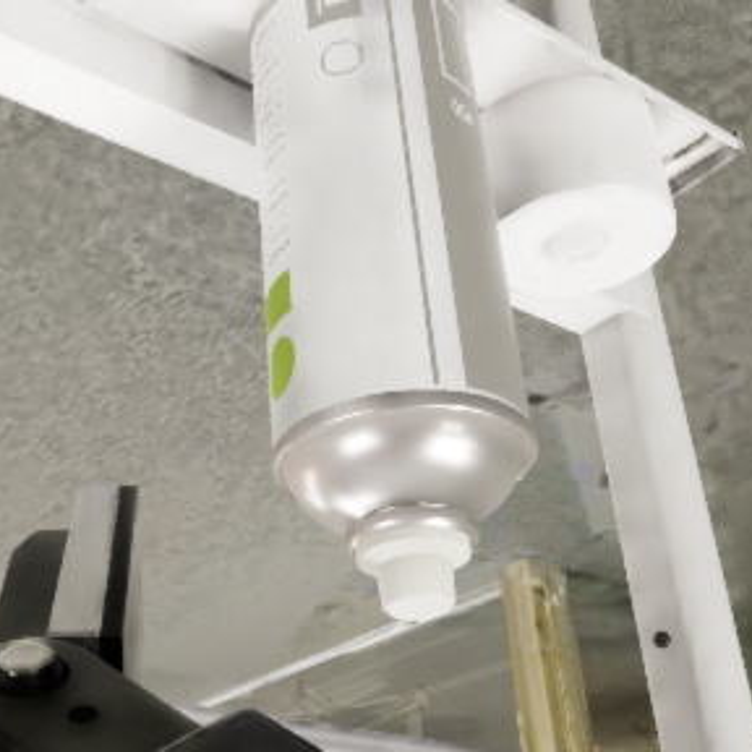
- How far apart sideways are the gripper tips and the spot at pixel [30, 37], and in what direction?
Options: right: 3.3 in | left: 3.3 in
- left: 3.3 in
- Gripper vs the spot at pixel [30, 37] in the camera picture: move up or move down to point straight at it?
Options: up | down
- up
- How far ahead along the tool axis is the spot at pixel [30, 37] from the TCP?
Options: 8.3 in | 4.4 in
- 8.3 in
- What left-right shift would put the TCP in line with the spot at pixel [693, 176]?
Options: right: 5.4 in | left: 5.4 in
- right: 5.4 in
